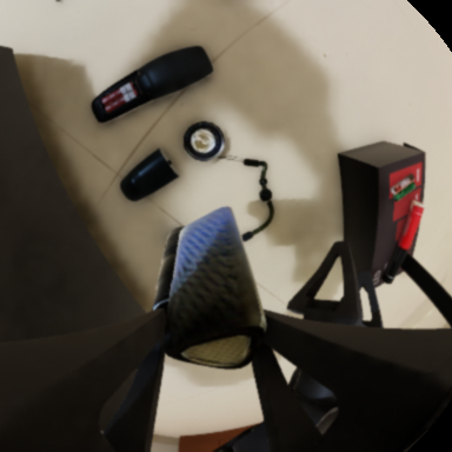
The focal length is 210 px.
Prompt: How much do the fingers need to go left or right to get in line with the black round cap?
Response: right 1.0 cm

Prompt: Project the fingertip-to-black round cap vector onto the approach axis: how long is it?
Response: about 17.3 cm

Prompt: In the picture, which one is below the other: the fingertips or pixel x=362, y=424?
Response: pixel x=362, y=424

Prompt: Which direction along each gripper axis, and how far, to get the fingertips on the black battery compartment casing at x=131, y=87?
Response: left 8.1 cm / up 18.4 cm / forward 15.2 cm

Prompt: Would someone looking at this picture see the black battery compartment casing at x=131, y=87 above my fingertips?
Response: yes

